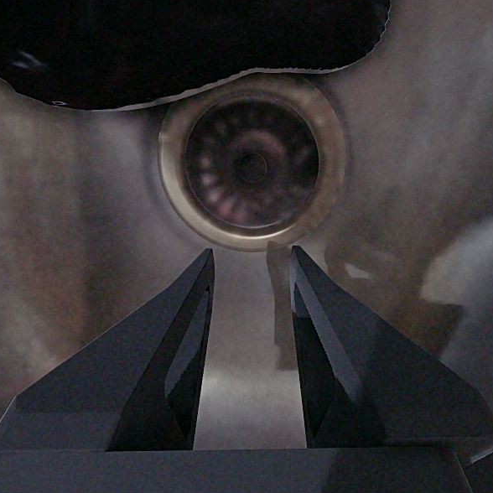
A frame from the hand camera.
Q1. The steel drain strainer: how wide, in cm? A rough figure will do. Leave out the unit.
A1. 8

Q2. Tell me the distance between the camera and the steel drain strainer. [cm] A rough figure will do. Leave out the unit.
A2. 17

